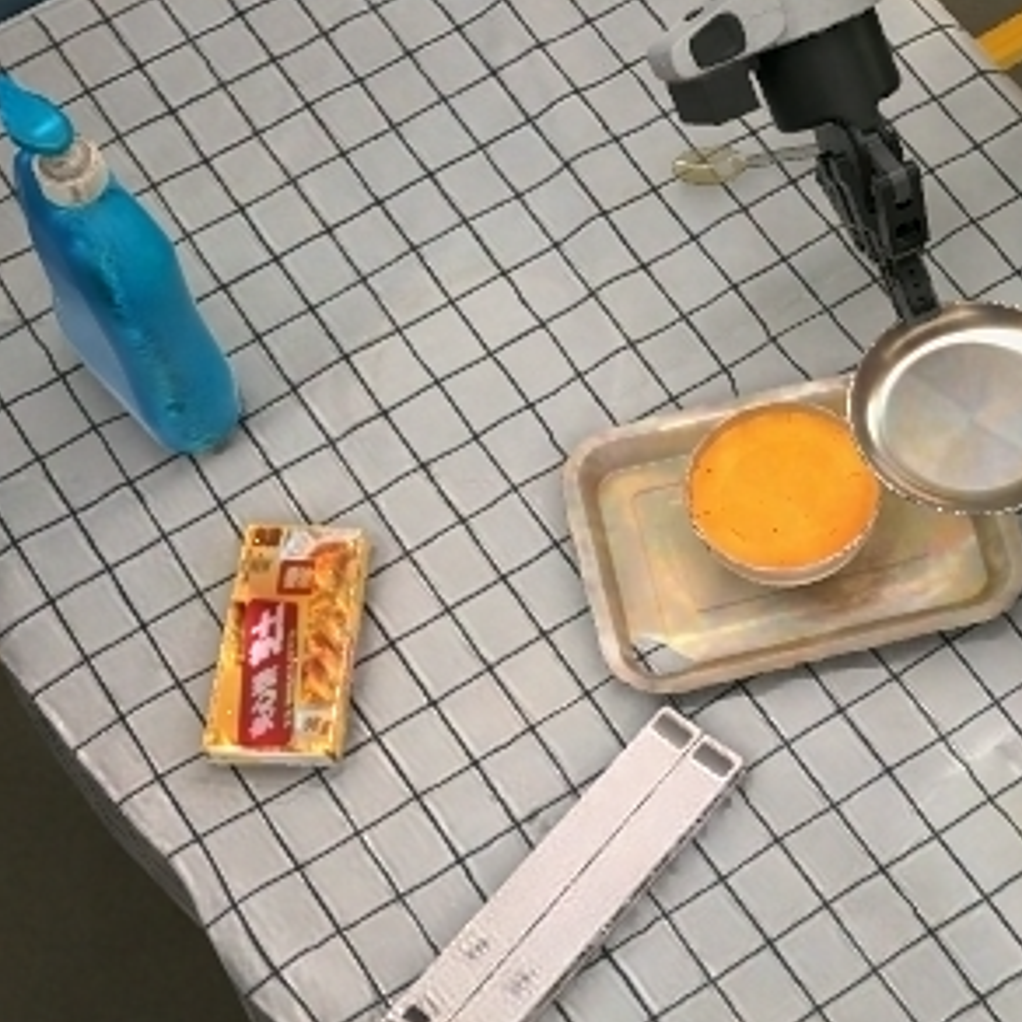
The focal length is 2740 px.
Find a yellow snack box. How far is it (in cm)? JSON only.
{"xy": [313, 603], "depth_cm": 161.1}
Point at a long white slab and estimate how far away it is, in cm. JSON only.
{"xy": [544, 911], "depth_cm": 151.6}
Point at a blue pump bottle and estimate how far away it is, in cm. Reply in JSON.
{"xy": [120, 243], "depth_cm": 151.7}
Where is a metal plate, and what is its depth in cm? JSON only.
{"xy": [946, 404], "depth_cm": 153.8}
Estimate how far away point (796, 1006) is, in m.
1.508
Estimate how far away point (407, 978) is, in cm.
151.9
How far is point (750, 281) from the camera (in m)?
1.742
